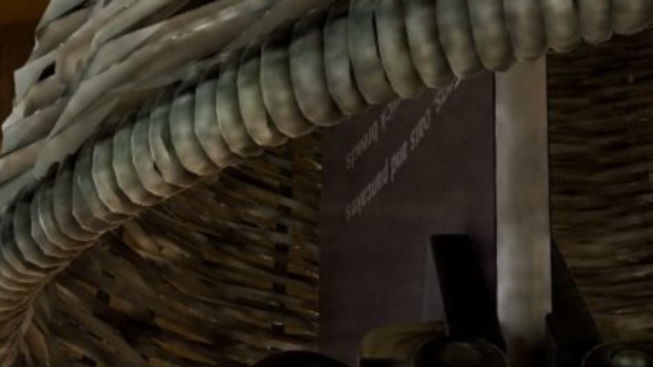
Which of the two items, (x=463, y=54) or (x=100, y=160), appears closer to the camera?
(x=463, y=54)

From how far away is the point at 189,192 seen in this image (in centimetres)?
27.4

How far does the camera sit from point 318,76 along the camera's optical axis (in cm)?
9.4

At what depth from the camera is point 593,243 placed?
1.114ft

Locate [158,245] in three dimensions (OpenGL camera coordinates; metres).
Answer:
(-0.043, -0.016, -0.264)

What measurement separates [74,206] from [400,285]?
119 millimetres

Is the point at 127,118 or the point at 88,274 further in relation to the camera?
the point at 88,274

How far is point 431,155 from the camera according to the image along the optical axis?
201mm

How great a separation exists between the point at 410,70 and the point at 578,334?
0.062 metres

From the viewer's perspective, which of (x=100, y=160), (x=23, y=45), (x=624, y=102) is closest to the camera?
(x=100, y=160)

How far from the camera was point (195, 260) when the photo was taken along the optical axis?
0.275m

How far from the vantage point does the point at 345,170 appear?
280 millimetres

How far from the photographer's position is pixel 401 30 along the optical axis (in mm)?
90

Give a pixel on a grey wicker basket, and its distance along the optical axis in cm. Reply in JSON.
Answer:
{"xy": [314, 30], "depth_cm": 9.6}

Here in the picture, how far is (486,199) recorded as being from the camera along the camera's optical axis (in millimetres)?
153

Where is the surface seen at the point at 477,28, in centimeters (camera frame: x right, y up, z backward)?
(1.3, 1.3, -8.7)

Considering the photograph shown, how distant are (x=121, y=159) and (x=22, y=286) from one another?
1.25 inches
